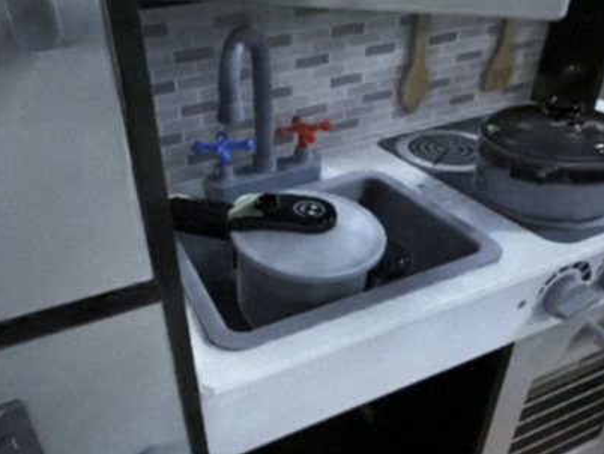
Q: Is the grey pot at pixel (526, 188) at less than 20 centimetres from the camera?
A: Nope
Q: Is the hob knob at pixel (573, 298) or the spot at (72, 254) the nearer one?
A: The spot at (72, 254)
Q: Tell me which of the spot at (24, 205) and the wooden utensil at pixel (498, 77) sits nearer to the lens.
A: The spot at (24, 205)
